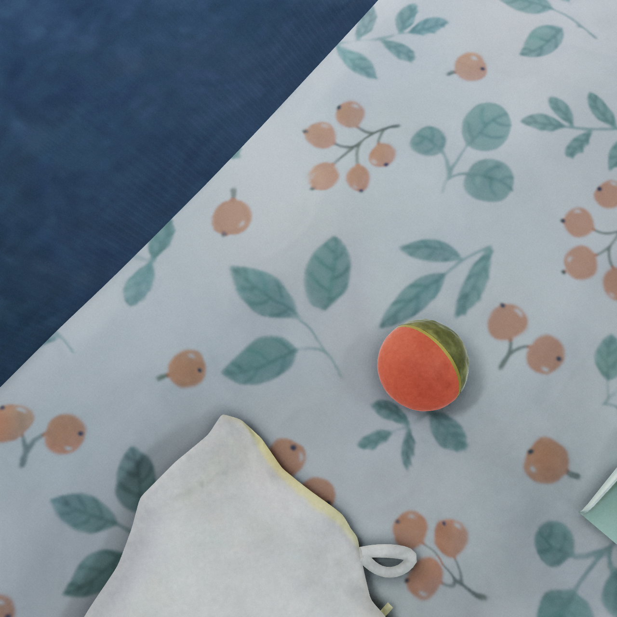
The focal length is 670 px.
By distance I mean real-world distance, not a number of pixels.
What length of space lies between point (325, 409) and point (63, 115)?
248 mm

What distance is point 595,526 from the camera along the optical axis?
369mm

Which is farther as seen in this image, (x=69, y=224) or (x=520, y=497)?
(x=69, y=224)

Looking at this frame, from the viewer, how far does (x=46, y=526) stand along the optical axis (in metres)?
0.364

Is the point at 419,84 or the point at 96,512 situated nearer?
the point at 96,512

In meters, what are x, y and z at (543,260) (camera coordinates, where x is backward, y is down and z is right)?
(-0.407, -0.029, 0.142)

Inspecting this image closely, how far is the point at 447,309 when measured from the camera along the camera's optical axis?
0.399m

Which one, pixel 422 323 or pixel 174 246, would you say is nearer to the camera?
pixel 422 323

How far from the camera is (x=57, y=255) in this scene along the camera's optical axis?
405 mm

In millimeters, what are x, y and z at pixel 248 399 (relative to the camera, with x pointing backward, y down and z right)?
(-385, 52, -34)

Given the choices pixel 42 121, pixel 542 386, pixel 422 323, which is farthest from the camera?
pixel 42 121

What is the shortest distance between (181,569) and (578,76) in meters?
0.381

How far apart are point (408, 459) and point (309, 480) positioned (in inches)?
2.21

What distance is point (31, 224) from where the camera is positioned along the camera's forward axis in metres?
0.410

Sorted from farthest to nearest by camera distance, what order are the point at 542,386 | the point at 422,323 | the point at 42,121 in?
the point at 42,121 > the point at 542,386 > the point at 422,323

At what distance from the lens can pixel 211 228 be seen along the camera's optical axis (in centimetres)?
40.9

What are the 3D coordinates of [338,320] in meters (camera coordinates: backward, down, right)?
(-0.396, 0.007, 0.017)

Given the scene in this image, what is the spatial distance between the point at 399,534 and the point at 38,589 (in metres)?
0.194

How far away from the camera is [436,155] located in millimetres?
423

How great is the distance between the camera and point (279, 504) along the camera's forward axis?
0.355 meters

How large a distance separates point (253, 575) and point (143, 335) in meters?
0.148

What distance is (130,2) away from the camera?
0.449 m
